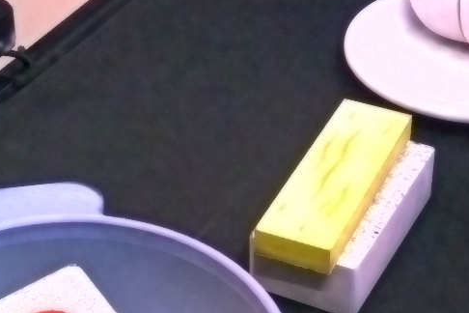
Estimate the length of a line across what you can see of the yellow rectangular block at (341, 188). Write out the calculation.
Physical size ≈ 2.6 cm
Opposite edges: (299, 164), (369, 205)
Size in pixels = √((369 − 299)² + (205 − 164)²) = 81 px
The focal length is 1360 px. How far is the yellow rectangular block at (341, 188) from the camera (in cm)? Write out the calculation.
Depth = focal length × physical size ÷ size in pixels = 1360 × 2.6 ÷ 81 = 43.7 cm
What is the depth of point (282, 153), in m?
0.497
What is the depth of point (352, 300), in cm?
42.0
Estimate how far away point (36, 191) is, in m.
0.390
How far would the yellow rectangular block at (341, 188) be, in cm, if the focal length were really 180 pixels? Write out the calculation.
Depth = focal length × physical size ÷ size in pixels = 180 × 2.6 ÷ 81 = 5.8 cm
